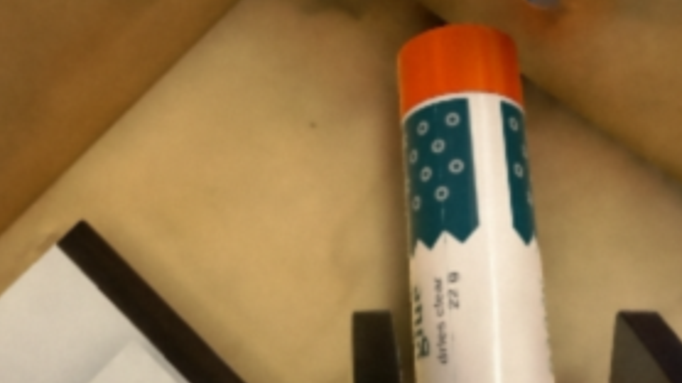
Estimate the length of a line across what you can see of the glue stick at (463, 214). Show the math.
Physical span ≈ 2.6 cm
Endpoints: (407, 218), (534, 210)
Span in the image = √((534 - 407)² + (218 - 210)²) = 127 px
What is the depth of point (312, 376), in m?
0.20
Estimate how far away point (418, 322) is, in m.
0.18
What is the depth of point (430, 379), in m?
0.17
